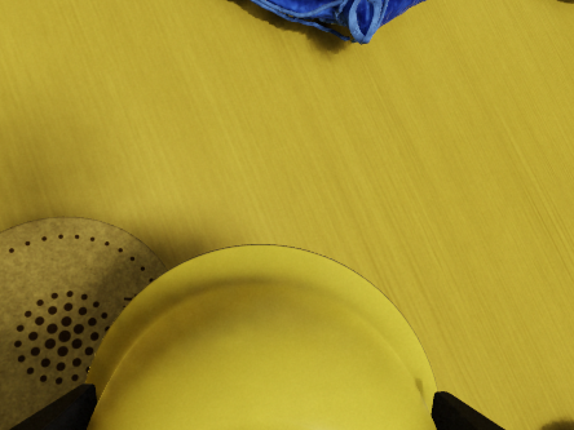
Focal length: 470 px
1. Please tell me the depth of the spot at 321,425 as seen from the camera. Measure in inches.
roughly 2.8 inches
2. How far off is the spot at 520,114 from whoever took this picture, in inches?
roughly 13.8 inches
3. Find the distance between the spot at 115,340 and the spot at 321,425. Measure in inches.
roughly 2.5 inches
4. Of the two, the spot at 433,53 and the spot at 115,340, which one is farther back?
the spot at 433,53
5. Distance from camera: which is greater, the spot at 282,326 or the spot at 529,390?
the spot at 529,390
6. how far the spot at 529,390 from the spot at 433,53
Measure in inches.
roughly 8.7 inches
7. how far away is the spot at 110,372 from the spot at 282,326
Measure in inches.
roughly 2.1 inches
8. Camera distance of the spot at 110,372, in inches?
roughly 4.3 inches
